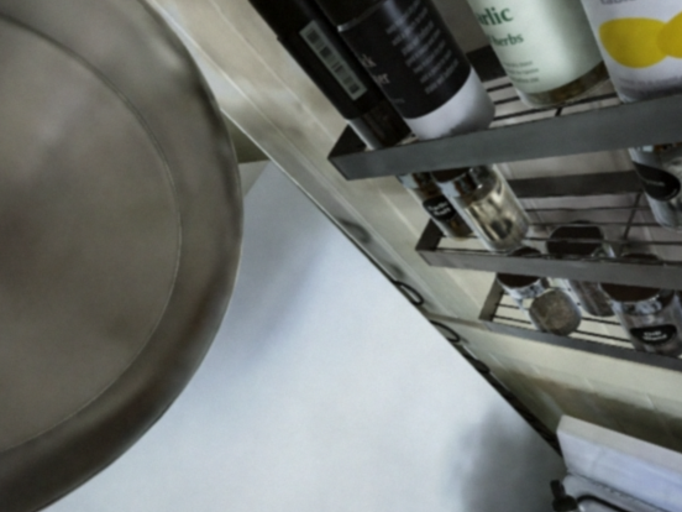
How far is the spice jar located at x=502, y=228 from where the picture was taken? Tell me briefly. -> The distance between the lens and the spice jar located at x=502, y=228 is 34.2 cm.
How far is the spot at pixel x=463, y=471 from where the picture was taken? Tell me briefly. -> The distance between the lens and the spot at pixel x=463, y=471 is 74.0 cm.
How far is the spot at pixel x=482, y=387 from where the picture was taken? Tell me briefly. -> The distance between the lens and the spot at pixel x=482, y=387 is 75.4 cm.
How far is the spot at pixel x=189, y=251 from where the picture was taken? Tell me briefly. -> The distance between the lens and the spot at pixel x=189, y=251 is 20.2 cm.
